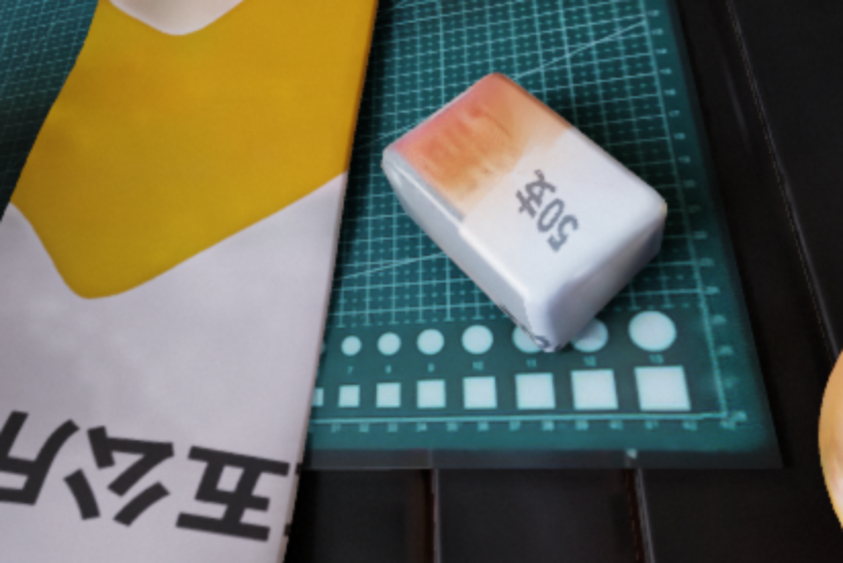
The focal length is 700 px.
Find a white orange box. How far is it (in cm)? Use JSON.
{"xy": [543, 189], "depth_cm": 21.5}
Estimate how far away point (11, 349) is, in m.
0.249
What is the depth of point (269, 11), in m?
0.314
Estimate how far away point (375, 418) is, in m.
0.230
